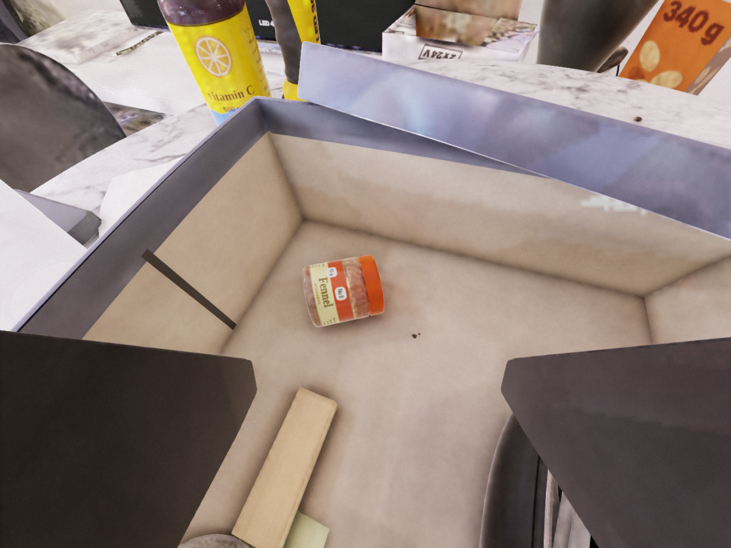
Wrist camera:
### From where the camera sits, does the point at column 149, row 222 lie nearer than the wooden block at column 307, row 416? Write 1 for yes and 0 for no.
1

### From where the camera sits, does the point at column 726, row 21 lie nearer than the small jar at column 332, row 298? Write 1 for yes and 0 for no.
0

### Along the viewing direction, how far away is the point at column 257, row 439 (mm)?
The depth is 180 millimetres.

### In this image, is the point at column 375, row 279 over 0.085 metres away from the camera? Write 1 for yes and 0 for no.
1

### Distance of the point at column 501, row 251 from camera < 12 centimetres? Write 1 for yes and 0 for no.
0

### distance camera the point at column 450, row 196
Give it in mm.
Somewhere near 200 millimetres.

